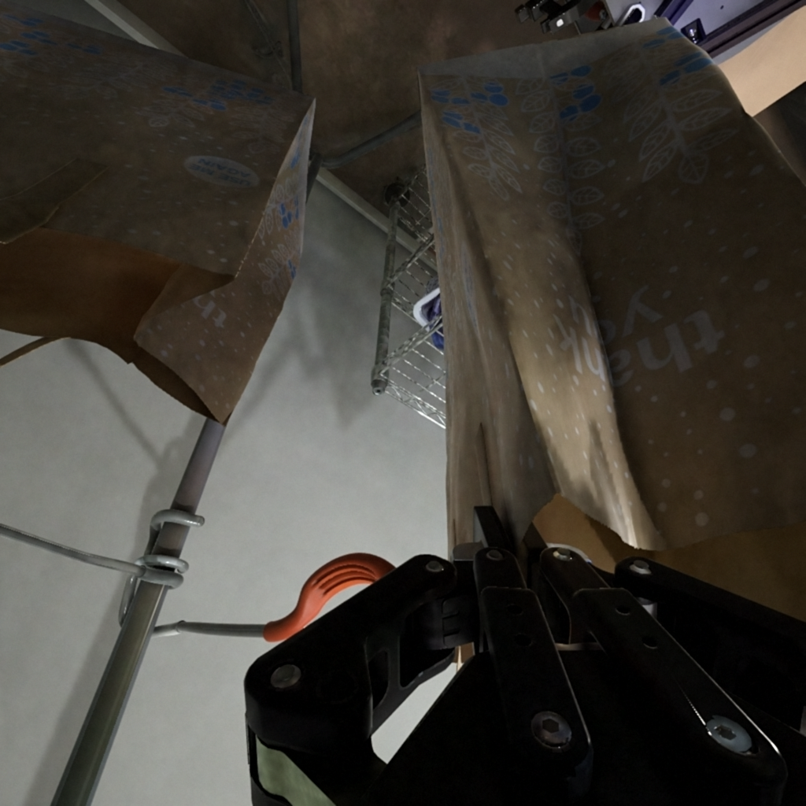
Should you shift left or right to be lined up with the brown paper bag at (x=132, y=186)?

Relative to the gripper, the brown paper bag at (x=132, y=186) is on the left.

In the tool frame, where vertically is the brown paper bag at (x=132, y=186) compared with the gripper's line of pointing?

The TCP, moving up or down in the tool frame to center on the brown paper bag at (x=132, y=186), needs to go 15.9 cm up.

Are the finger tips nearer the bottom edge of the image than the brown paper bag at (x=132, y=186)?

Yes.

